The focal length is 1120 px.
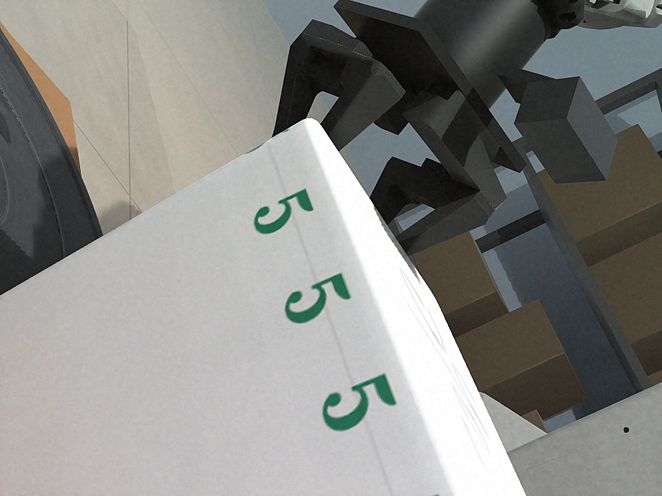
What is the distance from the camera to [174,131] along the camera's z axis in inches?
80.11

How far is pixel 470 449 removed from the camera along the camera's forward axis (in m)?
0.376

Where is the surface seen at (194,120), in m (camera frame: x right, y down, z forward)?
(-0.272, -0.255, 2.242)

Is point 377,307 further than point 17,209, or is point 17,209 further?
point 17,209

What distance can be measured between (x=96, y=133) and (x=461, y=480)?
132.2cm

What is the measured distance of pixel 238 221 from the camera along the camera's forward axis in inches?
17.35

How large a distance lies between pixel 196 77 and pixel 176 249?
6.780ft

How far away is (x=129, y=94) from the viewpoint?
1.852 meters

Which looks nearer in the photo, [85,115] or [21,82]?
[21,82]

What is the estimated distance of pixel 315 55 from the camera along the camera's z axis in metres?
0.513

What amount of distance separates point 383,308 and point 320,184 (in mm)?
72

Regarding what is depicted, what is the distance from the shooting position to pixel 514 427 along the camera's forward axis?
100.1cm

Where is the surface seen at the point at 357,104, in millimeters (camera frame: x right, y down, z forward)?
(11, -62, 480)

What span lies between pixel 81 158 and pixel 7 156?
0.758 m

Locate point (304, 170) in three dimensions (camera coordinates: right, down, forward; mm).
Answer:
(-10, -31, 441)

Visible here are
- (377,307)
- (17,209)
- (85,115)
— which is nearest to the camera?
(377,307)

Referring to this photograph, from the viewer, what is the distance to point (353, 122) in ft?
1.592

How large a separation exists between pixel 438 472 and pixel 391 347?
0.167 ft

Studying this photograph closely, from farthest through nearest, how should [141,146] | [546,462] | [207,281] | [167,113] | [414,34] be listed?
1. [167,113]
2. [141,146]
3. [546,462]
4. [414,34]
5. [207,281]

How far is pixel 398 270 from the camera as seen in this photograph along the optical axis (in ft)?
1.501

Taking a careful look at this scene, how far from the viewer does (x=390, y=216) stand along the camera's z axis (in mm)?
573

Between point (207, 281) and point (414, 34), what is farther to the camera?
point (414, 34)

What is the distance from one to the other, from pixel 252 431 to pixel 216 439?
0.046 feet
